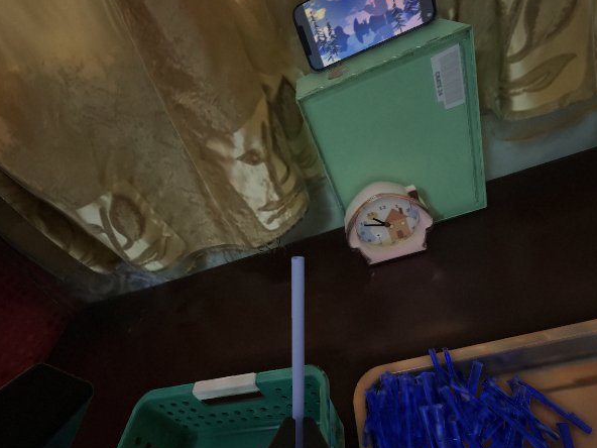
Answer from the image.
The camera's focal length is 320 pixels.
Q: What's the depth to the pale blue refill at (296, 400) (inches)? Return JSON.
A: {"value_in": 3.4}
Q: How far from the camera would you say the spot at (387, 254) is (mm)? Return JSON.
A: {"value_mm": 452}
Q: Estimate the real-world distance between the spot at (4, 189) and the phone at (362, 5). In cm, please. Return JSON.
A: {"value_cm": 55.9}
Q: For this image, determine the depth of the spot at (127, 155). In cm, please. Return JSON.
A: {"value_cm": 47.1}
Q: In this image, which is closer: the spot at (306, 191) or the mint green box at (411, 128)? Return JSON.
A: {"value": "mint green box at (411, 128)"}
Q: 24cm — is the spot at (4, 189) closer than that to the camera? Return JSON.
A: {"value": false}
